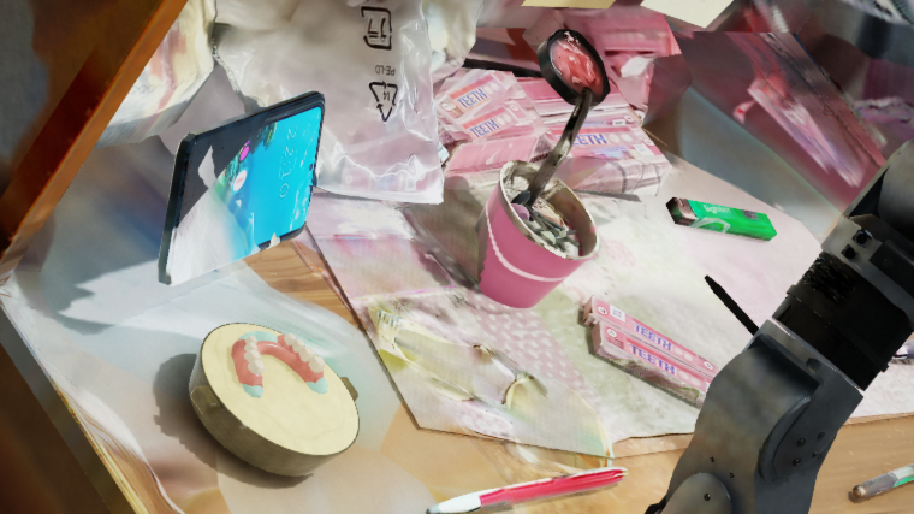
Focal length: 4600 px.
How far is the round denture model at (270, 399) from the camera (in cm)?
227.4
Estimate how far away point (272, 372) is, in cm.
228.5
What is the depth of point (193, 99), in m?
2.41
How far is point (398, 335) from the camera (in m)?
2.42
